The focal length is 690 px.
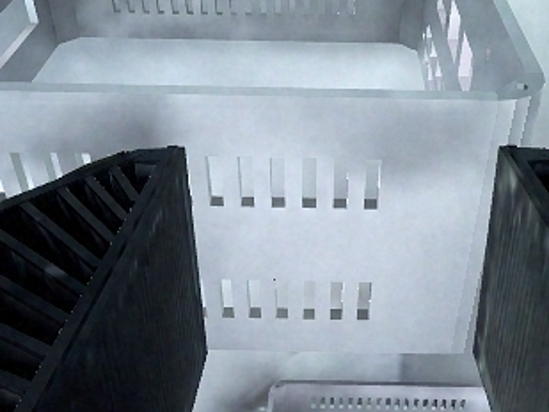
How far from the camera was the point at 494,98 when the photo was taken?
9.7 cm

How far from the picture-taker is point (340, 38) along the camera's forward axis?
23.8 centimetres

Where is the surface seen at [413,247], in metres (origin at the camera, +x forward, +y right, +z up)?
(0.116, 0.023, -0.007)

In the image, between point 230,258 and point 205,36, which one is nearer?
point 230,258

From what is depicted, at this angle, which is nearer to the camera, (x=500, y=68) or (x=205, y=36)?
(x=500, y=68)

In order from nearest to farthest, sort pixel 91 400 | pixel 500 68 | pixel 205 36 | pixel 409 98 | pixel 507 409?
pixel 91 400, pixel 507 409, pixel 409 98, pixel 500 68, pixel 205 36

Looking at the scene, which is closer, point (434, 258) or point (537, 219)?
point (537, 219)

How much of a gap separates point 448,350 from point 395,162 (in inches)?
1.82

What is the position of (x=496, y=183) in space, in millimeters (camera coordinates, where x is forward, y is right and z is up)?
(69, 23, 2)

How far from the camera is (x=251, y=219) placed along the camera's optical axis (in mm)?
114

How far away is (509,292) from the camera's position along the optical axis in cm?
6.4

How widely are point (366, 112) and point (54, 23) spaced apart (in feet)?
0.557

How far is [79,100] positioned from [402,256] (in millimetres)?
57

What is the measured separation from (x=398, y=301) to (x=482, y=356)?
49 millimetres

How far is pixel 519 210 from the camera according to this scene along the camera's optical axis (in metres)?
0.060

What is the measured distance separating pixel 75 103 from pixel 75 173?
0.041 meters

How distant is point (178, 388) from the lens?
0.219 feet

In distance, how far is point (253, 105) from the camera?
0.100m

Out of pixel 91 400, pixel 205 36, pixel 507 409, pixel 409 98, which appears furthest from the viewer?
pixel 205 36

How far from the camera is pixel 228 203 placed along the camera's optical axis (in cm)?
11.2

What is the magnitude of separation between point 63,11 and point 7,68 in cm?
4.2

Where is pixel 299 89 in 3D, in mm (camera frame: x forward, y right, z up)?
(100, 4, 17)

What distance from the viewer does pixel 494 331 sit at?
0.069 m
